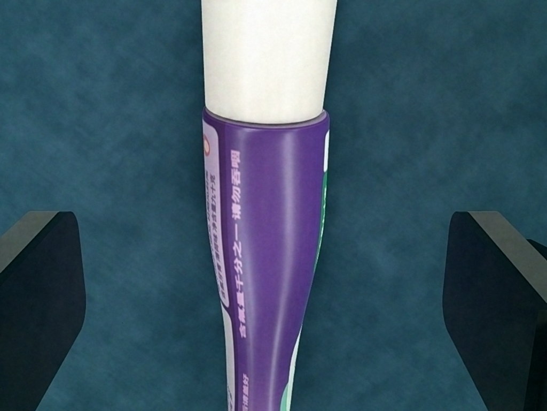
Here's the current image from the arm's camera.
which way to nudge the arm for pixel (219, 243), left or right
Left
How much approach distance remains between the fingertips and pixel (230, 8), in millimeters?
Approximately 48 mm
remaining TCP advance to pixel (241, 390), in millimeters?
Approximately 56 mm
in gripper frame, up/down to pixel (241, 390), in millimeters?
Down 66 mm
From the gripper's perspective, how far above or below its aim is pixel (230, 8), in millimeters?
Up 41 mm
how much do we shift the wrist sideways to center the fingers on pixel (230, 8)
Measure in millimeters.
Left 8 mm
How far off is pixel (219, 243) from whoever took this picture, in millimeters?
Approximately 173 mm
